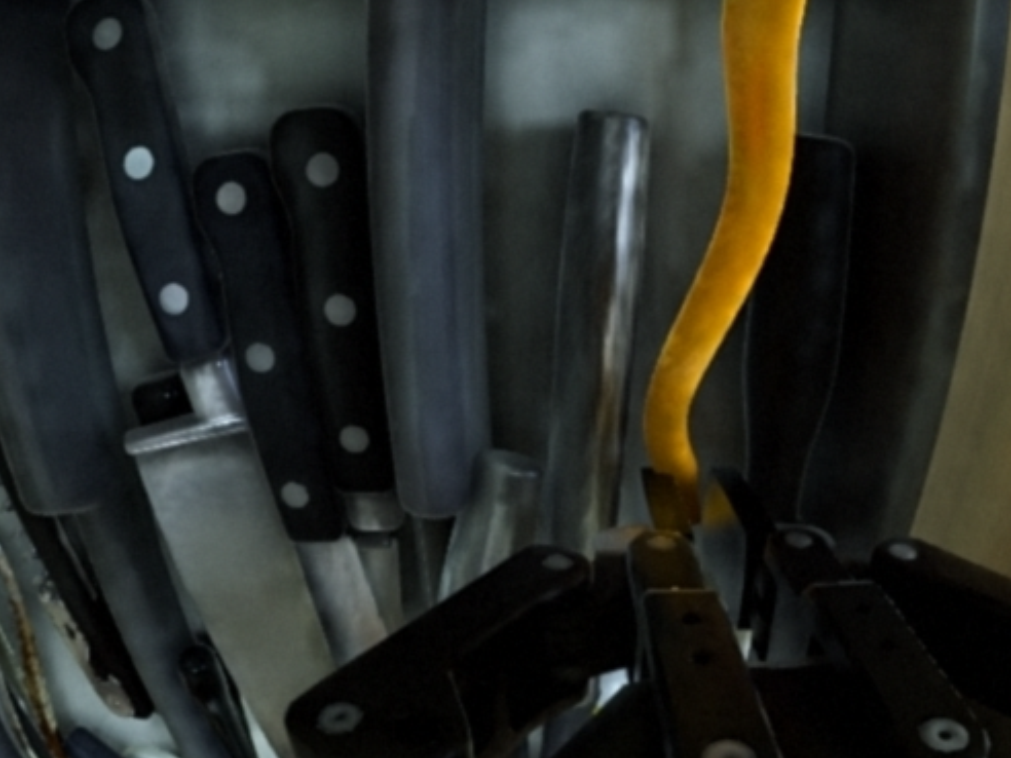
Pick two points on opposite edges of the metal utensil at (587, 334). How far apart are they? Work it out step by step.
Actual size ≈ 1.9 cm
Edges: (554, 332), (636, 339)
Size in the image = √((636 - 554)² + (339 - 332)²) = 82 px
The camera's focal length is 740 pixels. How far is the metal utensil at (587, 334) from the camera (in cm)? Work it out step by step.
Depth = focal length × actual size / size in the image = 740 × 1.9 / 82 = 17.1 cm
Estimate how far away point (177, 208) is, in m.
0.144
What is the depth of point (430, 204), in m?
0.136
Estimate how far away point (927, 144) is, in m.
0.134
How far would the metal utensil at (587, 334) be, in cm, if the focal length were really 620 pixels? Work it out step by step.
Depth = focal length × actual size / size in the image = 620 × 1.9 / 82 = 14.4 cm
